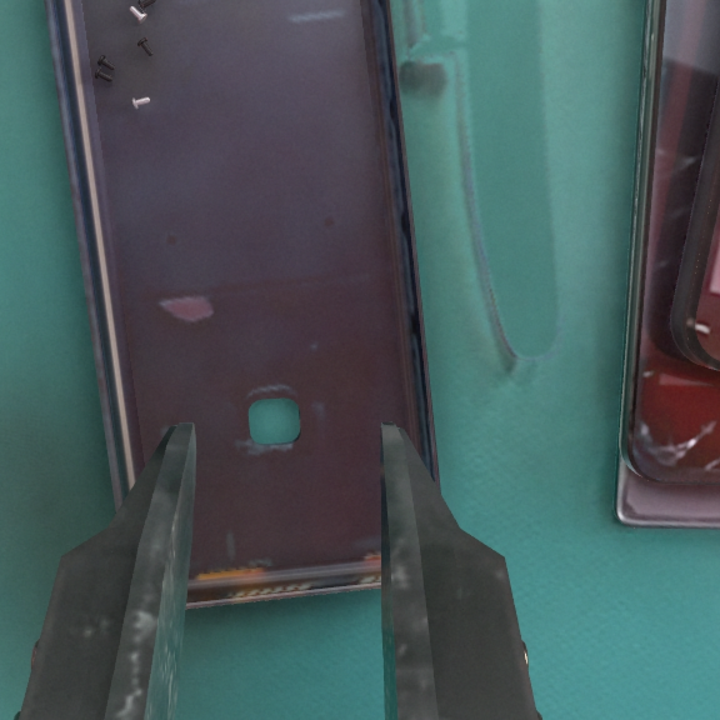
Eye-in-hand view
Question: How far is the fingertip position from the point at (711, 89)? A rough figure will do.
Answer: 13 cm

Question: How far is the fingertip position from the point at (318, 205)? A rough figure will do.
Answer: 8 cm

Question: How far is the fingertip position from the point at (696, 0)? A rough figure will do.
Answer: 14 cm

